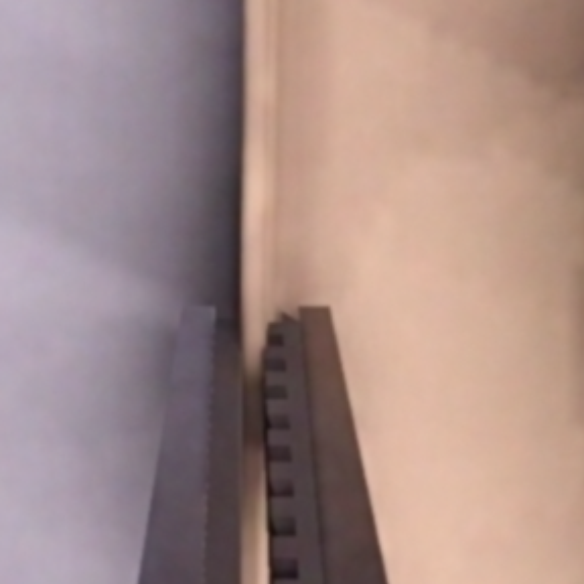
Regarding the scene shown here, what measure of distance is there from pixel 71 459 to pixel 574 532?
0.071 m

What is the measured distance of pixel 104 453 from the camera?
121 mm

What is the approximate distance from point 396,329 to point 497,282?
0.046 ft

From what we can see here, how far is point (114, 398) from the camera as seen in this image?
119 mm

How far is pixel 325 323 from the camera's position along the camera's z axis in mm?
97

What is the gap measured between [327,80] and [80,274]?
0.040m

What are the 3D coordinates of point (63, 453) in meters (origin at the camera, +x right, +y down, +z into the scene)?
(-0.031, 0.021, 0.120)

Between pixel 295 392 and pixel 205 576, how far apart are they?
0.073ft

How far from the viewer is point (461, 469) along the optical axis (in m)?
0.121

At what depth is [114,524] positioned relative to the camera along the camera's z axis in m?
0.125

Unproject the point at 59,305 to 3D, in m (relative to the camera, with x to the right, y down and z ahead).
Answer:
(-0.030, 0.002, 0.112)

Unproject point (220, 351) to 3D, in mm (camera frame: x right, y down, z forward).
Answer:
(-8, 6, 93)

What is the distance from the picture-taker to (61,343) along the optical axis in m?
0.114

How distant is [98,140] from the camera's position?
10.6 centimetres

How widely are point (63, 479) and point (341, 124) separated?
0.201 feet

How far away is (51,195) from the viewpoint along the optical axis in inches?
4.21

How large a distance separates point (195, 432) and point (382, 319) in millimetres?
35

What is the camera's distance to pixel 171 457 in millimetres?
80
